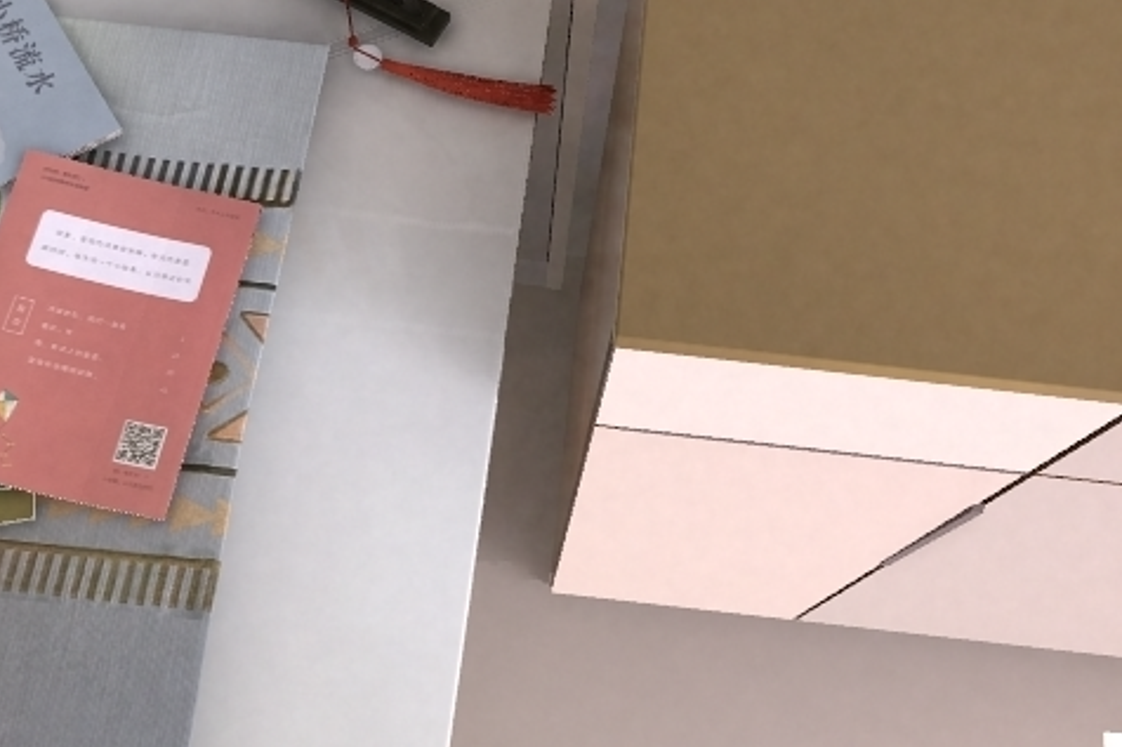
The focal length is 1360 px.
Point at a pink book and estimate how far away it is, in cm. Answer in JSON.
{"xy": [81, 246], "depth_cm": 93.0}
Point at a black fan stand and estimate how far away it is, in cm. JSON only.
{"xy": [397, 12], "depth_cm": 100.7}
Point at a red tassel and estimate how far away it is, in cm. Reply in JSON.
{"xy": [472, 83], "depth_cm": 99.5}
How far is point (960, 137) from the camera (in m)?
0.736
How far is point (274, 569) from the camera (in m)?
0.863
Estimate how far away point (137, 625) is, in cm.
84.4
